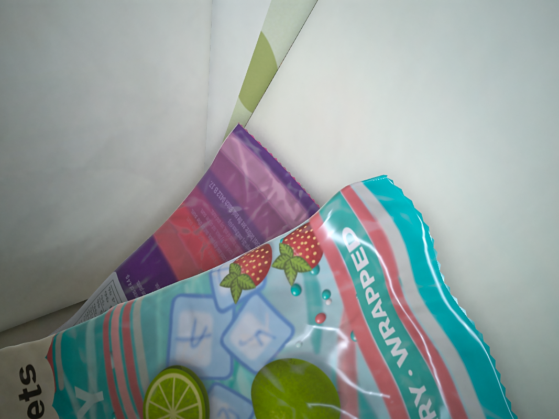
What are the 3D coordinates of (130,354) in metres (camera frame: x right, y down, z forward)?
(-0.038, 0.037, 0.119)

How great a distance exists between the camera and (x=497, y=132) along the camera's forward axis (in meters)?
0.12

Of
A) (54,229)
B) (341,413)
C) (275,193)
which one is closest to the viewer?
(341,413)

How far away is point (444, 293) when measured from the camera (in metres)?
0.10

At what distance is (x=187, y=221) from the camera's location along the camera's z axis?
0.600 ft

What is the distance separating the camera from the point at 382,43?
0.431 feet

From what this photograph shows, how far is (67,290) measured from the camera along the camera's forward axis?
0.23m

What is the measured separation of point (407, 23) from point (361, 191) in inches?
2.01

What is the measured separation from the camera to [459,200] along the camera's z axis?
0.13m

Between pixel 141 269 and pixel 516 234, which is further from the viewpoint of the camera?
pixel 141 269

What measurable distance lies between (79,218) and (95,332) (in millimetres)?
81

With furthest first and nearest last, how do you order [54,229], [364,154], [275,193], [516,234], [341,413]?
1. [54,229]
2. [275,193]
3. [364,154]
4. [516,234]
5. [341,413]

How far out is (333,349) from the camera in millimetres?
103

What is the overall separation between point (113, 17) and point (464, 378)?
13.4 cm

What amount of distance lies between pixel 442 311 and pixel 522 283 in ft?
0.12

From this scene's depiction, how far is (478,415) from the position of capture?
0.10 meters

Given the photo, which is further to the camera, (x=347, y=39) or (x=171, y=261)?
(x=171, y=261)

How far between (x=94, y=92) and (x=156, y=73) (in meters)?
0.02

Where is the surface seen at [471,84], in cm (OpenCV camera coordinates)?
(4.9, -3.2, 11.8)

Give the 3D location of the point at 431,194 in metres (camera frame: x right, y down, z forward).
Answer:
(0.045, -0.004, 0.137)

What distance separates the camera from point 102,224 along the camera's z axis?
8.10 inches

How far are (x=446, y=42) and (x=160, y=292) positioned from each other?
99mm
